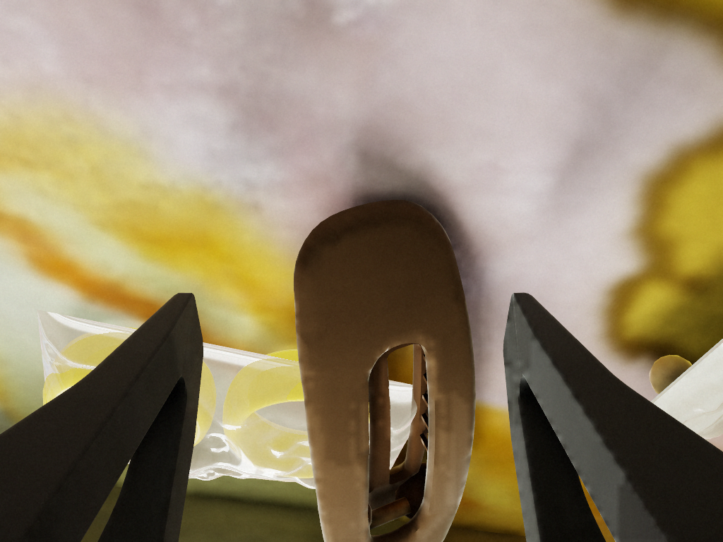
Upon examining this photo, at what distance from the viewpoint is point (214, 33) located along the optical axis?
12.1cm

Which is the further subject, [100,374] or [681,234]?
[681,234]

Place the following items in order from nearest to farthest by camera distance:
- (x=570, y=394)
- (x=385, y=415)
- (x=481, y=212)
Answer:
(x=570, y=394) < (x=481, y=212) < (x=385, y=415)

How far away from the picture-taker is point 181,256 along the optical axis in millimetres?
152

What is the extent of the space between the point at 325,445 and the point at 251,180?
2.05 inches

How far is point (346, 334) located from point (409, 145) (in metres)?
0.035

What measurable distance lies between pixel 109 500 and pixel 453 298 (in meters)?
0.126

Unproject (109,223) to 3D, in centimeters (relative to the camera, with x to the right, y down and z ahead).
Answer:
(-4.8, -0.9, 14.7)

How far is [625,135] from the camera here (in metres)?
0.130

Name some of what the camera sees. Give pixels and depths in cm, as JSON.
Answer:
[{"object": "brown oval hair clip", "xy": [367, 305], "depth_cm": 13.7}]

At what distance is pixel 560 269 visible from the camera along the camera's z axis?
0.151m

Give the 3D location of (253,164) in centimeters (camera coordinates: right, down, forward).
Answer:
(-1.9, -1.9, 13.7)

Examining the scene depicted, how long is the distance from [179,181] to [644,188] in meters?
0.082

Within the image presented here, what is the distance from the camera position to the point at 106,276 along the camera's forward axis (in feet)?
0.514

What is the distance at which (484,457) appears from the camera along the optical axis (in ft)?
0.656

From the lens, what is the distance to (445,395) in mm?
153

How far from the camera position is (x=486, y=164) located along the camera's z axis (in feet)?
0.443

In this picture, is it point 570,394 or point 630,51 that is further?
point 630,51
